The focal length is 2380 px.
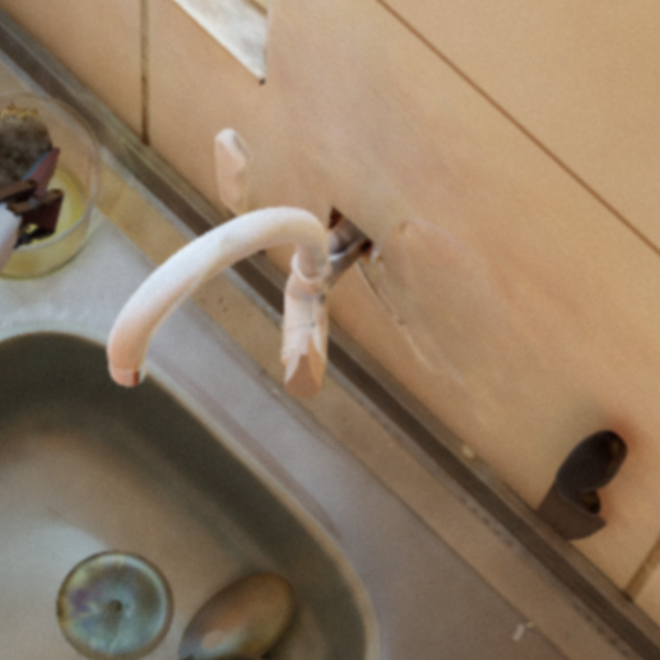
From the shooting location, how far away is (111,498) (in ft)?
5.799

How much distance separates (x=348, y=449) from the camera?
167.0cm

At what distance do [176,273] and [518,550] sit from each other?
1.503 feet

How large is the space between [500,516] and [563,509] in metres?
0.097

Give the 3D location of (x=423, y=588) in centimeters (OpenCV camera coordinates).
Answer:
(6.4, 17.8, 163.7)

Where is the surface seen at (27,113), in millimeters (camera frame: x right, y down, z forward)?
(-204, -146, 1605)

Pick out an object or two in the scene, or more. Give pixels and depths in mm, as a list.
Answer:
- metal ladle [253, 617]: 1735 mm
- tap lever [309, 376]: 1467 mm
- sink drain strainer [111, 621]: 1732 mm

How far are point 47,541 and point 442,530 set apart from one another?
0.305m

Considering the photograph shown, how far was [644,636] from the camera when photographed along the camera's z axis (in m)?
1.599

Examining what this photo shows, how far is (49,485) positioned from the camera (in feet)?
5.802

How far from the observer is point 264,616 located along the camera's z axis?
68.15 inches

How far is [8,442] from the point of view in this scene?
5.804 ft

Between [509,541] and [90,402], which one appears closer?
[509,541]

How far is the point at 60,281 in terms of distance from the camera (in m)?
1.702

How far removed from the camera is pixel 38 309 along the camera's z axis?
1693mm

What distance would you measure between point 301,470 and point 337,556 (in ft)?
0.218
